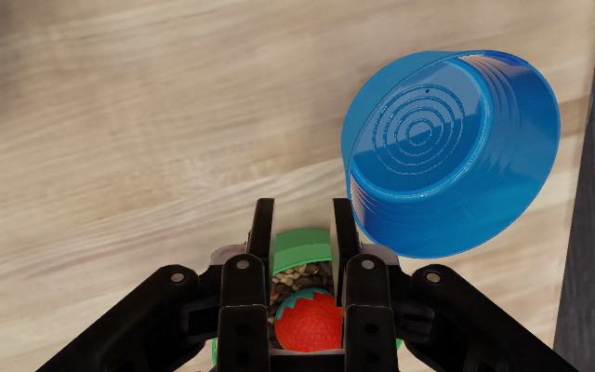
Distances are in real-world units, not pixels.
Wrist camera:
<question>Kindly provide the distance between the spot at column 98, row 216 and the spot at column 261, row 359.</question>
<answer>203 millimeters</answer>
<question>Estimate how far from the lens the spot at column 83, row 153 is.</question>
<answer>267 millimeters</answer>
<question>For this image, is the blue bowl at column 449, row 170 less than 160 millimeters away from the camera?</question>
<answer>no</answer>
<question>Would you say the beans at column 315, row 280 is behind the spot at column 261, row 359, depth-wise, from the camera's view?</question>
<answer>yes</answer>
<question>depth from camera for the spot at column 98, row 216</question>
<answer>286 millimeters</answer>
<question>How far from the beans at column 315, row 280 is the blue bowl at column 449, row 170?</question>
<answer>109 millimeters</answer>
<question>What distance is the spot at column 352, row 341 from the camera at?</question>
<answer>119 millimeters</answer>
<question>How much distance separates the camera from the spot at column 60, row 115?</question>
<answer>255 millimeters</answer>
